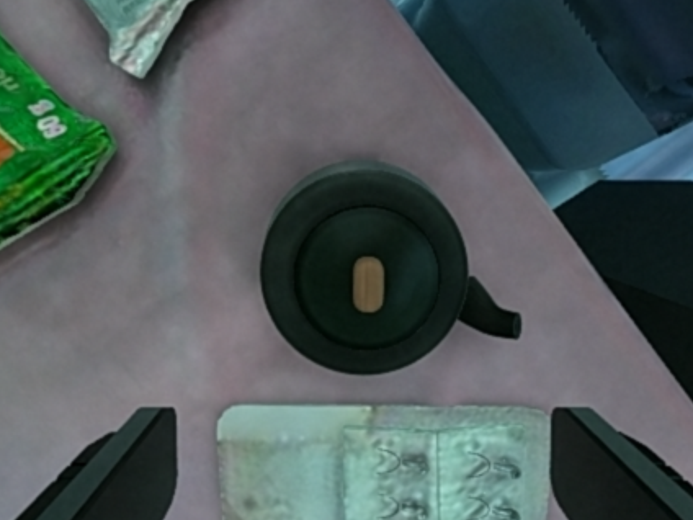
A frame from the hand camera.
**the depth at the black container at pixel (308, 210) (mm)? Use a full sentence.**
In camera coordinates, the black container at pixel (308, 210) has a depth of 175 mm.

**Need depth of pixel (141, 470) from the camera. (Unit: mm) Use a full sentence.**
Along the camera's viewing axis, pixel (141, 470) is 87 mm out.

**What is the true 3D distance from pixel (149, 463) to the black container at pixel (308, 210) (mm)? Use a full sentence.**
The distance of pixel (149, 463) from the black container at pixel (308, 210) is about 107 mm.

